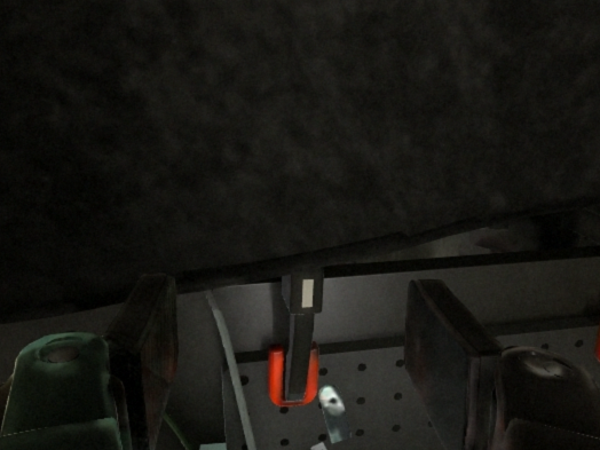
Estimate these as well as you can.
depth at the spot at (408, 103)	22.1 cm.
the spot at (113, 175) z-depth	20.7 cm.
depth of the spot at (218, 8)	19.5 cm.
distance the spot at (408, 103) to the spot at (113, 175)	12.1 cm.
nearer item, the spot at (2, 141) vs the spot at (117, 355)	The spot at (117, 355).
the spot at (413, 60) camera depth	21.5 cm.
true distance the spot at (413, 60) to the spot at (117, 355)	17.4 cm.
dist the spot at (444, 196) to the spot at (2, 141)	17.9 cm.
